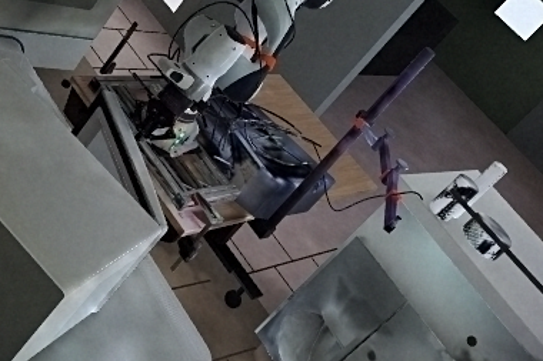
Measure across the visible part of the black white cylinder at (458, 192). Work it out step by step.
Real span ~ 16.6 cm
Edges: (435, 214), (472, 180)
Span in the image = sqrt((472 - 435)**2 + (214 - 180)**2) = 50 px
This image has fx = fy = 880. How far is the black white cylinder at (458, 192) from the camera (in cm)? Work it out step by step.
Distance = focal length * real span / span in the image = 880 * 16.6 / 50 = 292.2 cm
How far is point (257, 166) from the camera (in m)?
2.582
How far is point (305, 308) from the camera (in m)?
3.221
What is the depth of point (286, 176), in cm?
262.7
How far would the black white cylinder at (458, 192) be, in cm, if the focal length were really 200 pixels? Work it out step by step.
Distance = focal length * real span / span in the image = 200 * 16.6 / 50 = 66.4 cm
